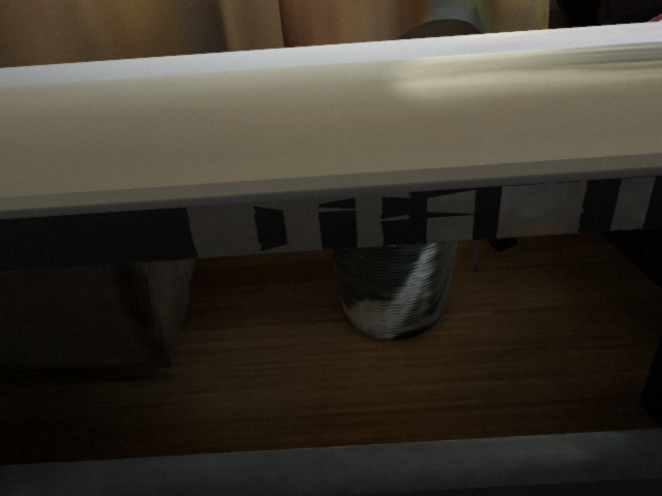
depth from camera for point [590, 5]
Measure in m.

2.38 meters

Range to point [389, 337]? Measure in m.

1.60 meters

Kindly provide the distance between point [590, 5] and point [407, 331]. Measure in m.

1.32 meters

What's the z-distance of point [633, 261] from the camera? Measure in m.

1.42 meters

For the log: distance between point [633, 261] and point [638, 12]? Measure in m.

0.50 meters

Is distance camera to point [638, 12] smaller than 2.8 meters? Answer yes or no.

yes

